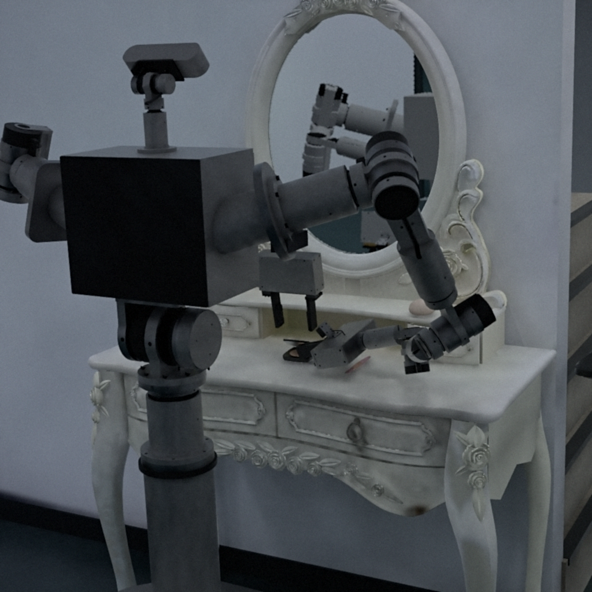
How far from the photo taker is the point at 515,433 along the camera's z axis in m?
2.231

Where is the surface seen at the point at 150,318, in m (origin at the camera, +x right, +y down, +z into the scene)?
(-0.255, 0.040, 1.843)

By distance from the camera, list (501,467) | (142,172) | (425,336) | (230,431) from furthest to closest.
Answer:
(230,431)
(501,467)
(425,336)
(142,172)

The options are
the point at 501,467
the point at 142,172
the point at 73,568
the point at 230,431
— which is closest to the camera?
the point at 142,172

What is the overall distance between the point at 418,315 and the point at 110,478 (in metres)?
0.814

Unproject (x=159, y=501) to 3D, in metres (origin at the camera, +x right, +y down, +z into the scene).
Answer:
(-0.247, 0.371, 1.900)

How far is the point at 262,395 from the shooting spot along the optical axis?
2.260 m

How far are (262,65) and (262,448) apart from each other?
909 mm

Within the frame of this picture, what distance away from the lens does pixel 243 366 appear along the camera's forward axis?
2.344 metres

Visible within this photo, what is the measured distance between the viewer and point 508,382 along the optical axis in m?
2.165

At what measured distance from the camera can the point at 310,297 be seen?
228.7 centimetres

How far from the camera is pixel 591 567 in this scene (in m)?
2.868

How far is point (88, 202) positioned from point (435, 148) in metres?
0.903

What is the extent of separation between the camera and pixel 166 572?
1.931 metres

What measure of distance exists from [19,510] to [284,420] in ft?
4.617

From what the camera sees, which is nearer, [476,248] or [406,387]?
[406,387]

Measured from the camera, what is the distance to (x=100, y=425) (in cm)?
243.8

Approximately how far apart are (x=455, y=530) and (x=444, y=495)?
0.246ft

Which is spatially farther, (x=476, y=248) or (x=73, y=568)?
(x=73, y=568)

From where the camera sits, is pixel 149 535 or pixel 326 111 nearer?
pixel 149 535

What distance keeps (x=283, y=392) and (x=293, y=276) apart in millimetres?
253

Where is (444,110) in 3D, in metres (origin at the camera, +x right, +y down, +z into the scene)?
(0.327, -0.408, 2.317)

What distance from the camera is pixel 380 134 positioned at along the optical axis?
1727 millimetres
